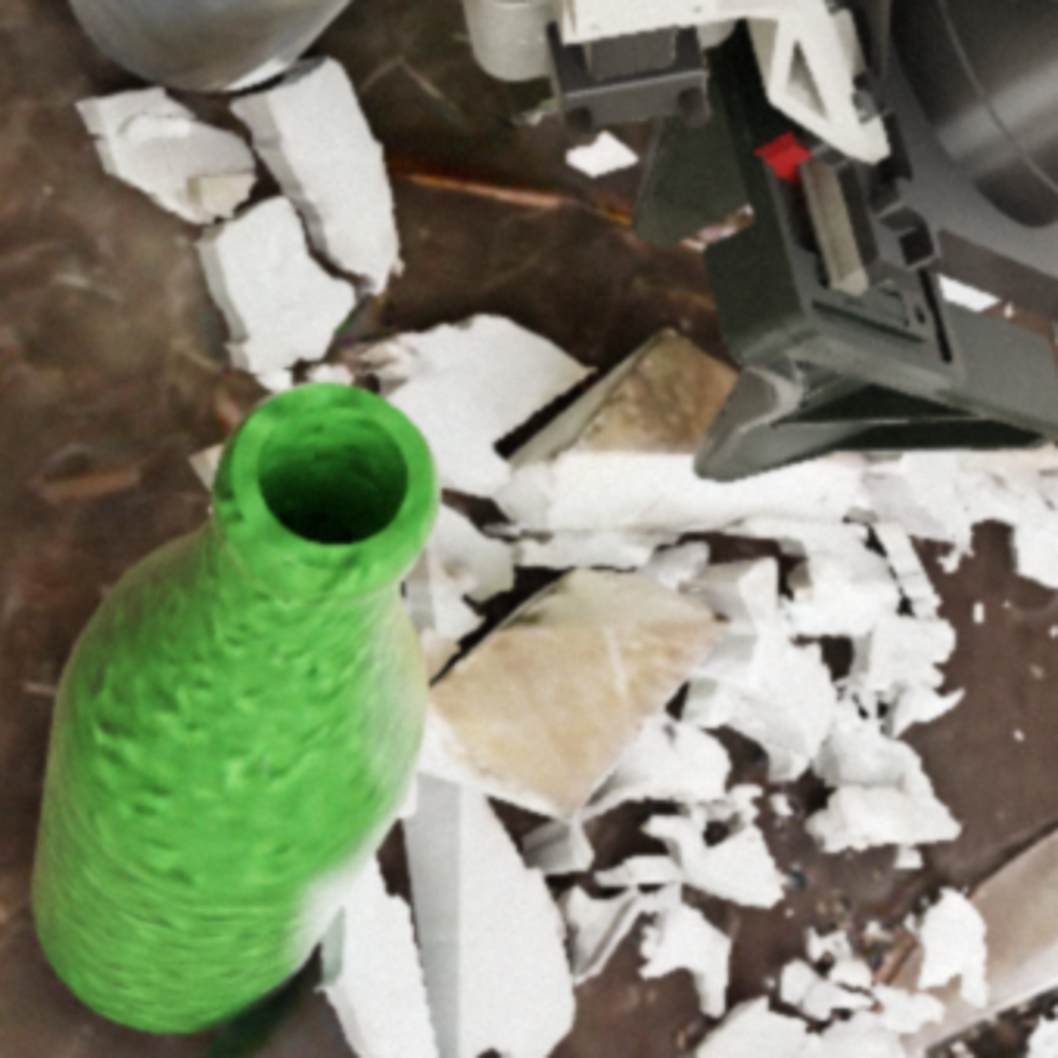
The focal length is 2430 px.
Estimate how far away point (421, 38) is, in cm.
58.2
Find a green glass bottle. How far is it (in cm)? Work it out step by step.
Pixel: (275, 760)
Opposite edges: (96, 613), (400, 807)
Size in the image = √((400 - 96)² + (807 - 613)²) = 361 px
Real size ≈ 5.4 cm
Depth = focal length × real size / size in the image = 2430 × 5.4 / 361 = 36.3 cm
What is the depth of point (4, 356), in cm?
52.0
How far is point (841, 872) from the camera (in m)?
0.529
